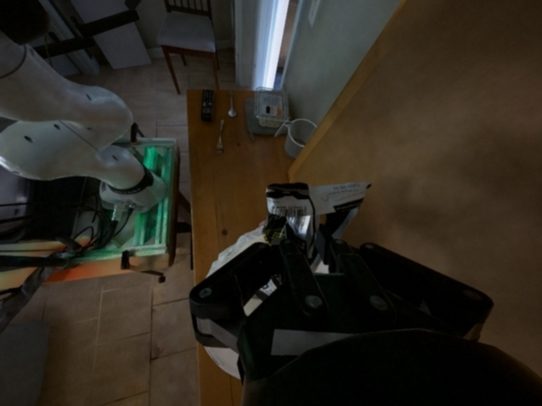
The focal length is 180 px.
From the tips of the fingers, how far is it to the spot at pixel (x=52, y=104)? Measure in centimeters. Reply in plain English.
About 44.6 cm from the spot at pixel (x=52, y=104).
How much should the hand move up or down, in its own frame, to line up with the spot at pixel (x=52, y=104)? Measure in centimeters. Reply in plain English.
It's 15.0 cm up in the gripper's frame.
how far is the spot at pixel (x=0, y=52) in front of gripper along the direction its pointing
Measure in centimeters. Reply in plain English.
About 9.2 cm.
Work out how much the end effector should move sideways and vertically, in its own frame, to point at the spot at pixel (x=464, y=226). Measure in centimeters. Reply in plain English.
You'd move 21.3 cm right and 1.6 cm down.
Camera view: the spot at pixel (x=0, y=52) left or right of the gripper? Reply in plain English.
That's left.
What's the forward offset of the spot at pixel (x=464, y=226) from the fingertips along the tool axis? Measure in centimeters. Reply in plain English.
Approx. 5.4 cm.
